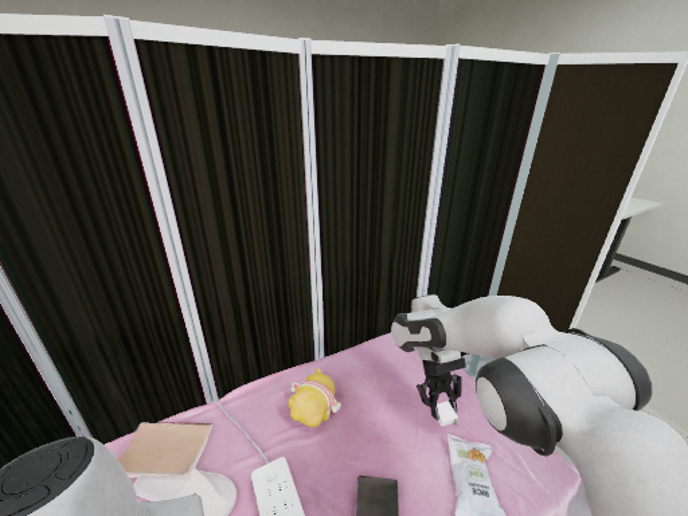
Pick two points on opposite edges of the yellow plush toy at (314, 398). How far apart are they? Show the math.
Physical span ≈ 15.5 cm
Edges: (290, 413), (334, 387)
Span in the image = sqrt((334 - 290)^2 + (413 - 387)^2) = 51 px
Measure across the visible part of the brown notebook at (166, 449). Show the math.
Physical span ≈ 22.4 cm
Edges: (123, 449), (203, 449)
Span in the image = 203 - 123 = 80 px
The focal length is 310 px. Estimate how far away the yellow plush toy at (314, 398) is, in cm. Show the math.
Distance = focal length * physical span / span in the image = 310 * 15.5 / 51 = 94.2 cm
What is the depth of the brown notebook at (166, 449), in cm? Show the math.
Distance = focal length * physical span / span in the image = 310 * 22.4 / 80 = 86.8 cm
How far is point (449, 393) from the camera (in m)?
0.882
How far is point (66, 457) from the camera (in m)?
0.233
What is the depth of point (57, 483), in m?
0.215
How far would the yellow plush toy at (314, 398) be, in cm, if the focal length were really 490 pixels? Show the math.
Distance = focal length * physical span / span in the image = 490 * 15.5 / 51 = 148.9 cm
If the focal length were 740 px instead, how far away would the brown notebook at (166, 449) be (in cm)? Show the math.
Distance = focal length * physical span / span in the image = 740 * 22.4 / 80 = 207.2 cm
